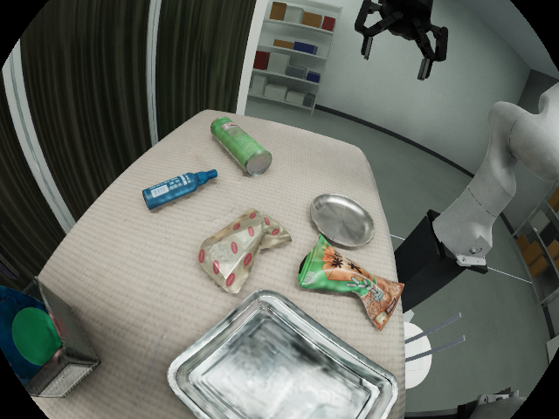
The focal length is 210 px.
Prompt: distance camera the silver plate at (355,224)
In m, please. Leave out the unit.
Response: 0.417

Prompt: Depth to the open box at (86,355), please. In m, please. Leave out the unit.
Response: 0.128

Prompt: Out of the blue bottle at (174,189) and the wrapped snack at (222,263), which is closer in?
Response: wrapped snack

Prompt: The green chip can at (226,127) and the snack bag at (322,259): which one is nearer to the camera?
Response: snack bag

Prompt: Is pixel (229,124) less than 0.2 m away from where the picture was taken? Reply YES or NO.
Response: NO

